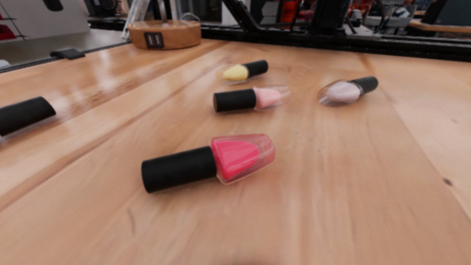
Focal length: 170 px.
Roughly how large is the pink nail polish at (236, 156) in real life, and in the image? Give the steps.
True span ≈ 3.0 cm
Endpoints: (215, 162), (274, 147)
Span in pixels = √((274 − 215)² + (162 − 147)²) = 61 px
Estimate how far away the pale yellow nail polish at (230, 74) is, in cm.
17.5
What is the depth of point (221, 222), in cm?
7.0
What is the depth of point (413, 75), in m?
0.21
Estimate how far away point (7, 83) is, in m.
0.18
